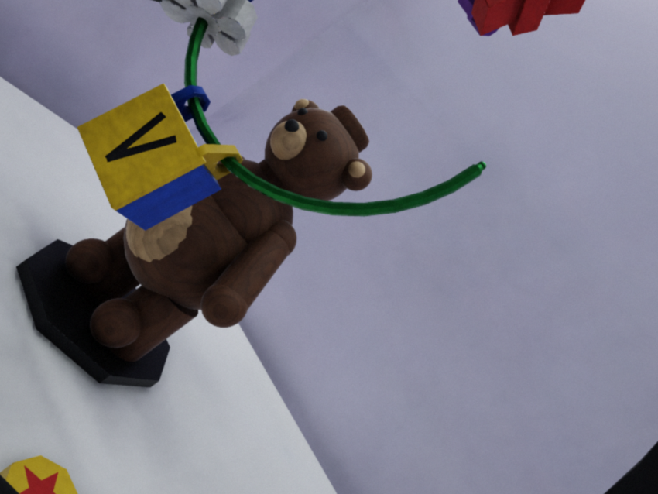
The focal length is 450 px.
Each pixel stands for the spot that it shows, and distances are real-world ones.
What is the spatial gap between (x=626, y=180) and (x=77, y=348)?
2.071ft

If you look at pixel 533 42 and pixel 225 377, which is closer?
pixel 225 377

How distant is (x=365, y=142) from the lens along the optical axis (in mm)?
336

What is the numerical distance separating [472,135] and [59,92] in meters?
0.549

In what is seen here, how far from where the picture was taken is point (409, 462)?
539 millimetres

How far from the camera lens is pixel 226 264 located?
308 mm

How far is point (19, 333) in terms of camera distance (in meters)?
0.275

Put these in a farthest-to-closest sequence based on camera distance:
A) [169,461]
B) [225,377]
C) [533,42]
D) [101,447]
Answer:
1. [533,42]
2. [225,377]
3. [169,461]
4. [101,447]

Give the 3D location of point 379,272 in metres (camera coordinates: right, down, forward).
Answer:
(0.071, 0.035, 0.615)

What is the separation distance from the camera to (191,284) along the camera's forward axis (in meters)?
0.307

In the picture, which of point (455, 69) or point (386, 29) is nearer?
point (455, 69)

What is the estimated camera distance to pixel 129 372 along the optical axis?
0.322 metres

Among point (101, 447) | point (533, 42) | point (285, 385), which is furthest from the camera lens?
point (533, 42)

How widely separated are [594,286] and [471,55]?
0.385m

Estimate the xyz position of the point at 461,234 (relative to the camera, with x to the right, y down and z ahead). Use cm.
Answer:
(18.1, -1.7, 60.2)

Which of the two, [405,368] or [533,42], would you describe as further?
[533,42]

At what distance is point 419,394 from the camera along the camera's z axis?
21.95 inches

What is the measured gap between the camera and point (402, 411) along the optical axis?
557 millimetres

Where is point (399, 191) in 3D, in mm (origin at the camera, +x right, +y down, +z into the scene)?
(102, -79, 642)

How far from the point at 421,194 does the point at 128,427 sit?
0.250 m

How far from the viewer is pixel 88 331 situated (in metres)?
0.314

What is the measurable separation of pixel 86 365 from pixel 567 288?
521 mm

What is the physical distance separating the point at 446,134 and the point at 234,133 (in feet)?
1.108
